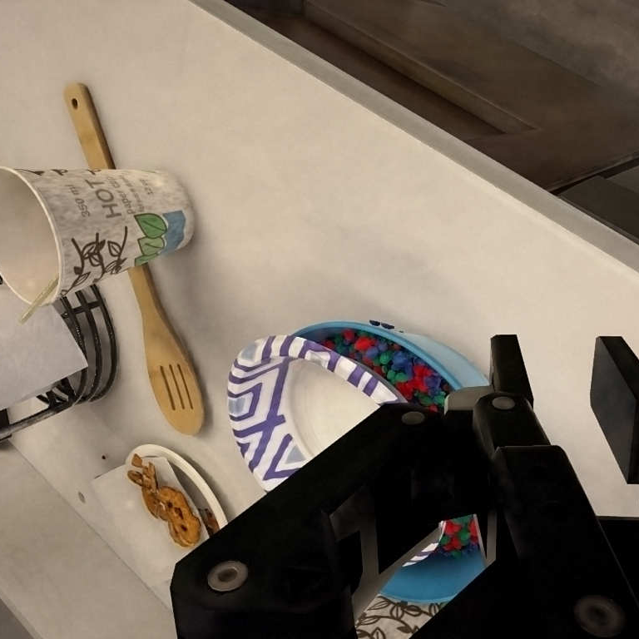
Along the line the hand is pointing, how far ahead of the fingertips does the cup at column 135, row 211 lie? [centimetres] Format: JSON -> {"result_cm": 25.0}
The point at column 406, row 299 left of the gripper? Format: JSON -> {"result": true}
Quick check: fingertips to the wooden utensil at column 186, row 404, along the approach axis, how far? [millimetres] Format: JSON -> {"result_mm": 306}
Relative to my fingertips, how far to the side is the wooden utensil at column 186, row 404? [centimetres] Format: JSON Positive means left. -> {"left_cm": 24.3}
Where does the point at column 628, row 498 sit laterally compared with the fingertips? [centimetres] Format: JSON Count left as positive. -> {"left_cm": -7.9}
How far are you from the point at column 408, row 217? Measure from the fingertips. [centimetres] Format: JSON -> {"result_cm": 21.5}
